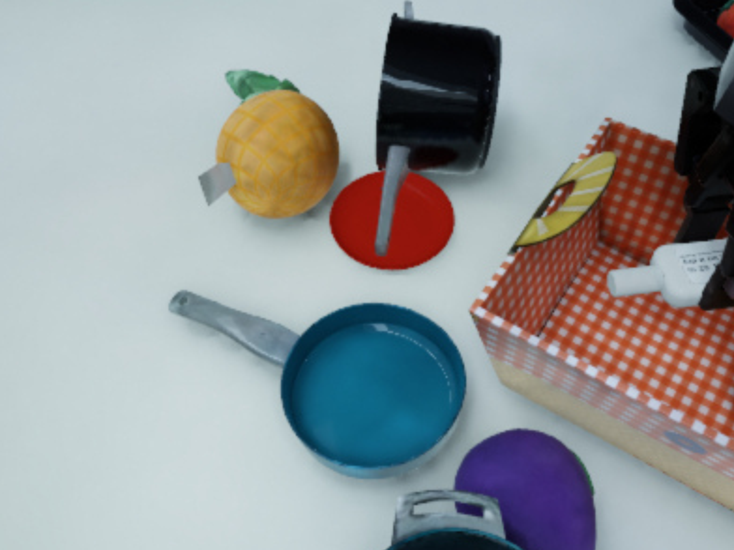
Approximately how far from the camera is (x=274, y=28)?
2.224ft

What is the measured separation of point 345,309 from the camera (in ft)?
1.46

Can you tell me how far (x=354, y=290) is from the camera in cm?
48.4

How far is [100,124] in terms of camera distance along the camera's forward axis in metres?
0.61

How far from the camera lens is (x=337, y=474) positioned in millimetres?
405

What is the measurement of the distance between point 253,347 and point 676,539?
27.4cm

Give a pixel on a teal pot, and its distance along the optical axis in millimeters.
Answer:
[491,522], 306 millimeters

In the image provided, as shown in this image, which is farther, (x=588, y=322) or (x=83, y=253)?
(x=83, y=253)

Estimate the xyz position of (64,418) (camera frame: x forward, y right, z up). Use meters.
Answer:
(0.438, -0.195, -0.093)

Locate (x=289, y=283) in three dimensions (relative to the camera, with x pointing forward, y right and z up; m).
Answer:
(0.491, -0.056, -0.006)

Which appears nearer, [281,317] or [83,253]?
[281,317]

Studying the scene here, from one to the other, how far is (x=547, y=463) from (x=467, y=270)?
179 mm

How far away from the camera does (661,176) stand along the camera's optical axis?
0.43 m

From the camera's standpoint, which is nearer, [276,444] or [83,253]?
[276,444]

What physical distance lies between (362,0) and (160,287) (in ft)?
1.26

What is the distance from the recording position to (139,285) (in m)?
0.50

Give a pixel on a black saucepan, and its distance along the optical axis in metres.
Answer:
(463, 75), 0.465 metres

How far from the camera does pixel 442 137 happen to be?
1.576 ft

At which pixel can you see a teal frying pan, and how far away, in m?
(352, 363), 0.447 m

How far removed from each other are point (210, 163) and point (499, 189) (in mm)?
240
